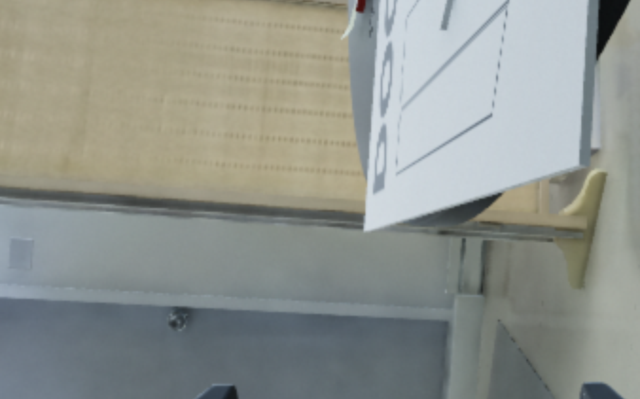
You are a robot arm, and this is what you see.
### From the spot at <300, 201>, how far is the spot at <421, 6> (metres)? Tell me briefly.
I'd say 1.71 meters.

### Which is farther away in this picture, the spot at <421, 6> or the white booklet @ <487, 86>? Tell me briefly.
My answer is the spot at <421, 6>.

### How far back from the lens is the spot at <493, 150> (metres)? Tell me briefly.
The depth is 0.22 meters.

### Work out which of the light wooden panel @ <269, 120> and the spot at <442, 150> is closer to the camera. Tell me briefly.
I'd say the spot at <442, 150>.

### Find the distance between the white booklet @ <487, 86> and the light wooden panel @ <269, 120>. Report lengths in metres. Tell me briefly.
My estimate is 1.87 meters.

### Please give distance of the spot at <286, 110> from the spot at <442, 150>. Report lengths in metres. Tell me briefly.
That's roughly 1.83 meters.

### What is the depth value of the spot at <332, 208> (metres)? Tell me briefly.
The camera is 2.05 meters from the spot at <332, 208>.

### Find the distance between the spot at <339, 214> and the camera. Report lengths in metres. Tell me briefly.
2.08 meters from the camera.

